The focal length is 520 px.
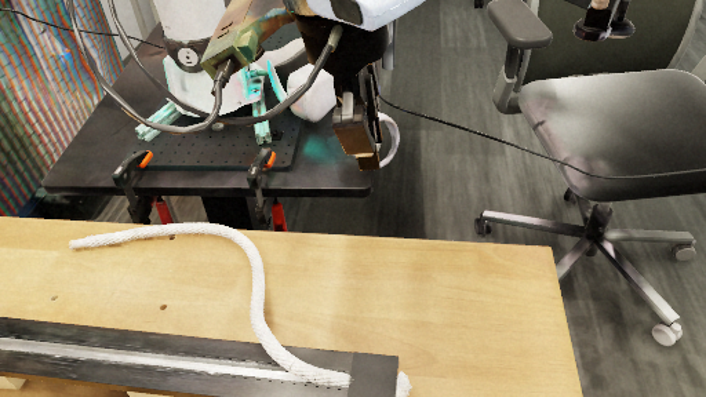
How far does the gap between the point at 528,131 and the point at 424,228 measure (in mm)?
757

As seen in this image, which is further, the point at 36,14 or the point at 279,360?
the point at 36,14

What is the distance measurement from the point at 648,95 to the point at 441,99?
1195 millimetres

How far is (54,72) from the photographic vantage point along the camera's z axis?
72.82 inches

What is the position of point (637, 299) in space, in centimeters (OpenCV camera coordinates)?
(84.5, 30.1, 153.9)

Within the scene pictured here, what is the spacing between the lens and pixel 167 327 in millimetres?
668

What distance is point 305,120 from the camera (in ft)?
3.373

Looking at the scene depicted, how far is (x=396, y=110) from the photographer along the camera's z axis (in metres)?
2.404

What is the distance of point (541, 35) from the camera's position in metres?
1.171

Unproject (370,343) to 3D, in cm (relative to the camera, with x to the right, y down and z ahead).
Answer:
(2.1, 17.8, 63.4)

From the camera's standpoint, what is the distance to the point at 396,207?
1.903 m

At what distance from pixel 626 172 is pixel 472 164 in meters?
0.977

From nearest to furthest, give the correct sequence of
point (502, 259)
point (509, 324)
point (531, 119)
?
point (509, 324) → point (502, 259) → point (531, 119)

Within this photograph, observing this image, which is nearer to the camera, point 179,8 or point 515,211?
point 179,8

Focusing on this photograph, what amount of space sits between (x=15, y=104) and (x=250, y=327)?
1481 millimetres

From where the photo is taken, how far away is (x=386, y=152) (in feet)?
7.099

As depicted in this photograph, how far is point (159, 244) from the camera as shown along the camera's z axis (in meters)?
0.783
